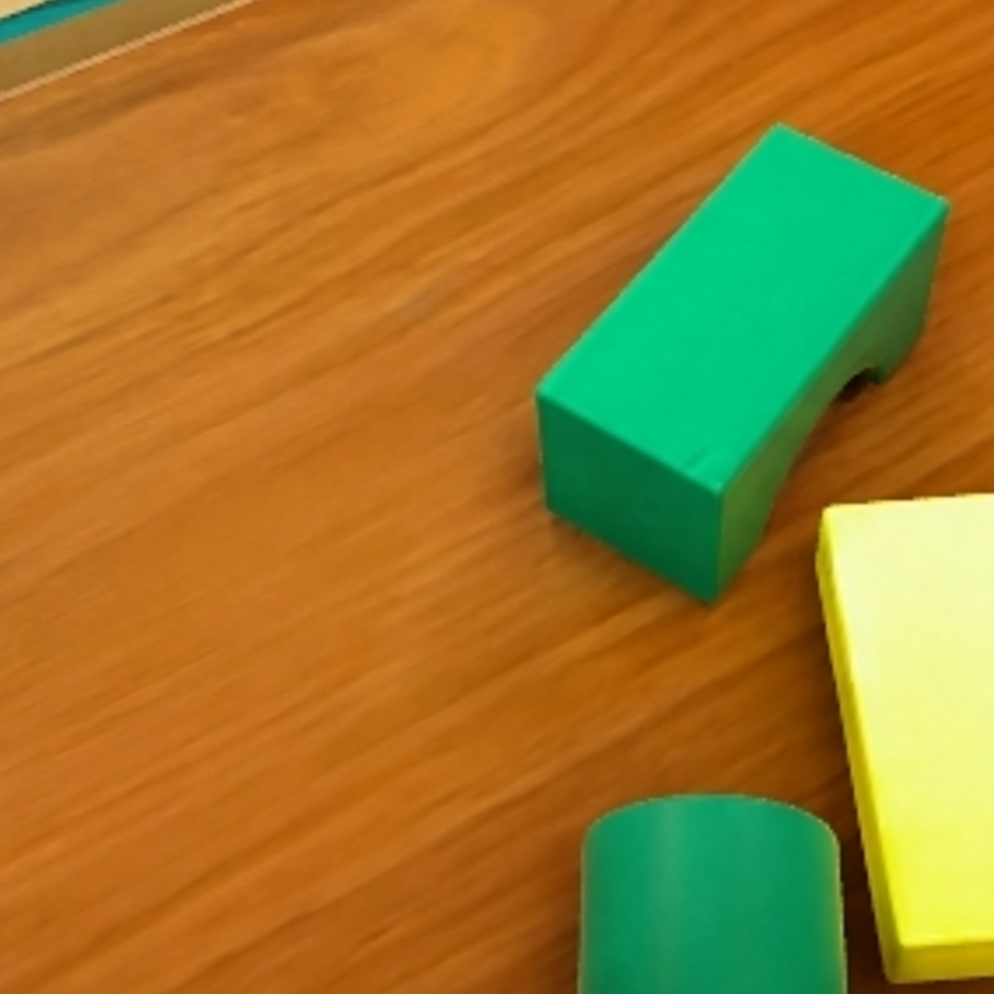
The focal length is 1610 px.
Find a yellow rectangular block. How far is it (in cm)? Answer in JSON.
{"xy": [981, 624], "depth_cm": 20.4}
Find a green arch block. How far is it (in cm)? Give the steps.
Pixel: (834, 264)
Endpoints: (594, 535), (876, 168)
Span in pixels = sqrt((876 - 594)^2 + (535 - 168)^2) = 463 px
True span ≈ 6.5 cm
Depth = focal length * true span / span in pixels = 1610 * 6.5 / 463 = 22.6 cm
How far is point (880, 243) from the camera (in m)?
0.221
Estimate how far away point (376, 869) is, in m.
0.204
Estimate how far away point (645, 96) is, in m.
0.280
